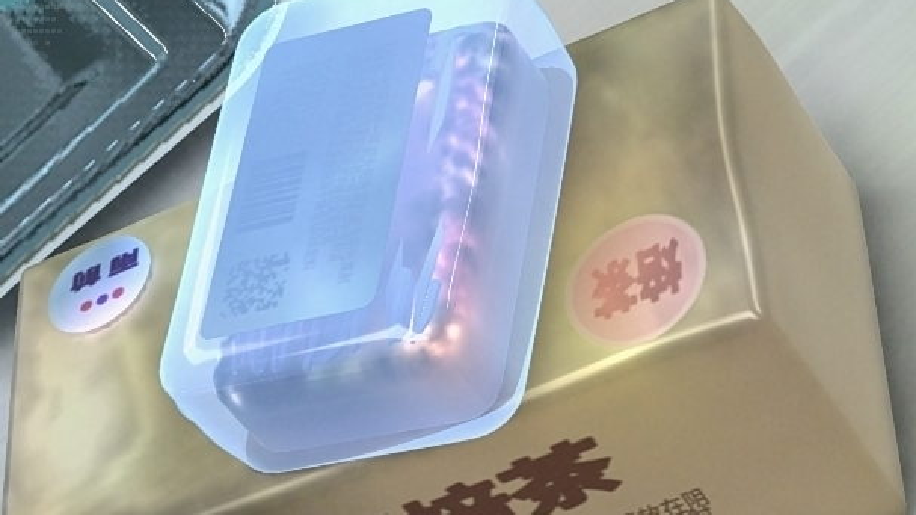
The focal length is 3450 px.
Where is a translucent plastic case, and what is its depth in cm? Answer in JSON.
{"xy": [385, 100], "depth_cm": 61.2}
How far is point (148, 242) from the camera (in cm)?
67.2
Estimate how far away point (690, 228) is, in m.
0.607
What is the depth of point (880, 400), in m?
0.641
